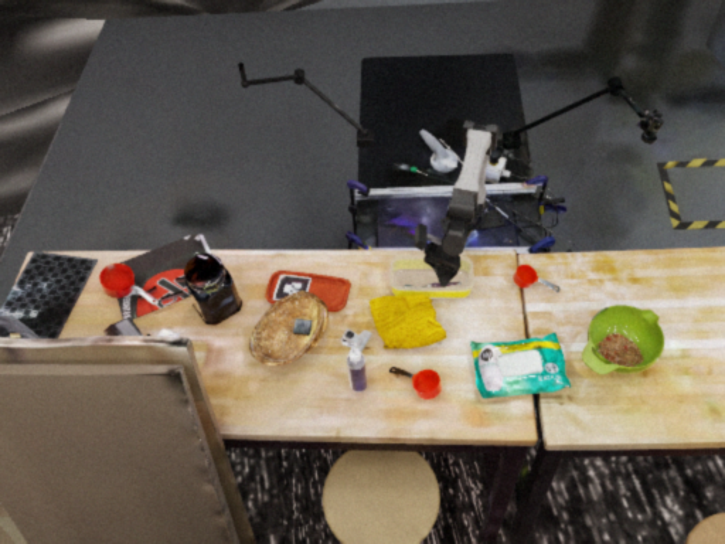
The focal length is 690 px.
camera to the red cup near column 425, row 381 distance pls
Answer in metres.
Depth: 1.83m.
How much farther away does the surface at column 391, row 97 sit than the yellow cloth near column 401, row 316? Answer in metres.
Estimated 0.77m.
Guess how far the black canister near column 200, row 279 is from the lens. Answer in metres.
Close to 1.86m.
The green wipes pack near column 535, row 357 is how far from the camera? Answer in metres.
1.81m from the camera.
